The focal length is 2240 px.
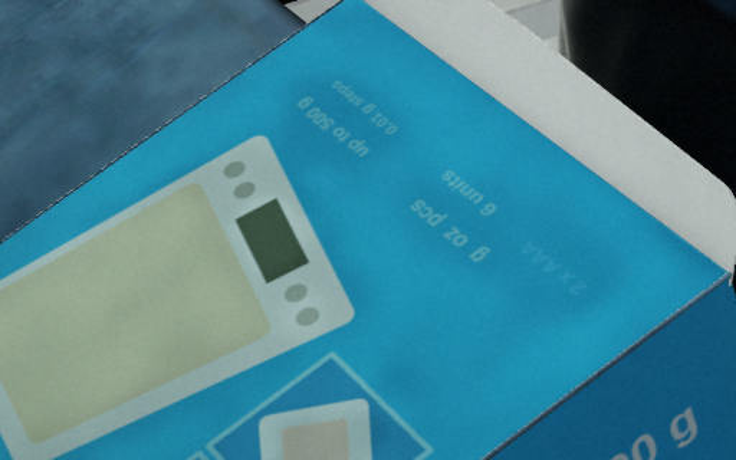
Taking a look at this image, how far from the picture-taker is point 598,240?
1.425 ft

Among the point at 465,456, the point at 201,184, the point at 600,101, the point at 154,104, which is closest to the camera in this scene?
the point at 465,456

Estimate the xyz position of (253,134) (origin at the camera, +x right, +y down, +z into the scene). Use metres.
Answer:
(-0.025, -0.021, 0.486)

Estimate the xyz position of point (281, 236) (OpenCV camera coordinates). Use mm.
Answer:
(-18, 1, 462)

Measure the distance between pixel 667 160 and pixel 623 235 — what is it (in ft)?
0.058

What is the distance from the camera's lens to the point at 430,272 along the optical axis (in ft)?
1.451

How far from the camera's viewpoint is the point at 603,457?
0.426 m

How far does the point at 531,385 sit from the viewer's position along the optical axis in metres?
0.415

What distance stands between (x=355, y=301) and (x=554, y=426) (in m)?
0.052

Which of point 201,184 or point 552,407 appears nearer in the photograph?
point 552,407

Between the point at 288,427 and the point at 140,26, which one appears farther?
the point at 140,26

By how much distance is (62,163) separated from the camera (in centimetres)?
59.0

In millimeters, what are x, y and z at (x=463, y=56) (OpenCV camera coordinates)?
(20, -37, 477)

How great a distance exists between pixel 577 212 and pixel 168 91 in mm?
185

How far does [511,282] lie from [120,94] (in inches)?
7.83

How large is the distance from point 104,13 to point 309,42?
14.3 cm

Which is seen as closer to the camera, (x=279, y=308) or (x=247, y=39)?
(x=279, y=308)

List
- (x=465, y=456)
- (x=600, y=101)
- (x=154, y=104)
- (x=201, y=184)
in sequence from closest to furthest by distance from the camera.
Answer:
(x=465, y=456) < (x=600, y=101) < (x=201, y=184) < (x=154, y=104)

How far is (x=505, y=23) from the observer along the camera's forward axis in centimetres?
46.1

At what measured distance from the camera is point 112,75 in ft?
1.998

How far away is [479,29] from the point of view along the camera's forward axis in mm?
469

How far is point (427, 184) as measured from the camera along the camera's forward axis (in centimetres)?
45.9
